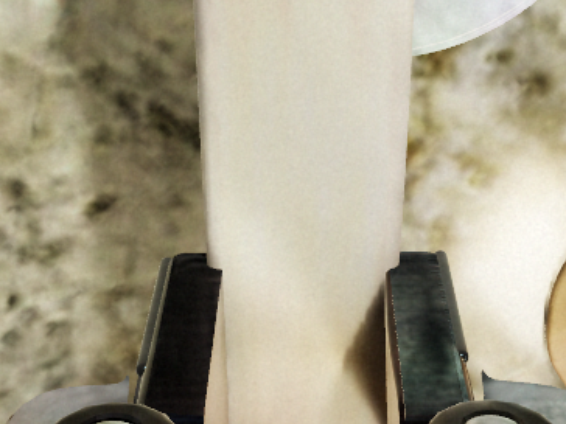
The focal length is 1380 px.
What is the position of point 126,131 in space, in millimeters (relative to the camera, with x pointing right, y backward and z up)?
(-31, -271, 16)

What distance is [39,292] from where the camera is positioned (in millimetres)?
285

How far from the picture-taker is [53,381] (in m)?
0.294

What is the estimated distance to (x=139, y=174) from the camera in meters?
0.275

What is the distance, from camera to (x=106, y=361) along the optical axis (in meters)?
0.291

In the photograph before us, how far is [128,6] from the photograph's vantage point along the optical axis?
10.29 inches

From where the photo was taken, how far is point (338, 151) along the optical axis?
146 mm

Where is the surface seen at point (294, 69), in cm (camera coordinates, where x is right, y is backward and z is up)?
(0.1, -14.2, 1.5)

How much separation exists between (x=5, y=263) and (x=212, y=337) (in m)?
0.154

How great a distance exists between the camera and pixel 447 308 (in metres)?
0.143

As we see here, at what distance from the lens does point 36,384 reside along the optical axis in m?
0.294

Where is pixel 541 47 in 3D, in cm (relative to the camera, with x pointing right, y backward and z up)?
(5.0, -26.3, 3.2)

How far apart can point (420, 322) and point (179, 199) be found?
0.143m

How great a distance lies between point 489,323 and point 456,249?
19 mm

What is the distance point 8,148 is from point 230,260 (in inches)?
5.21

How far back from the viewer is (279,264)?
0.151m
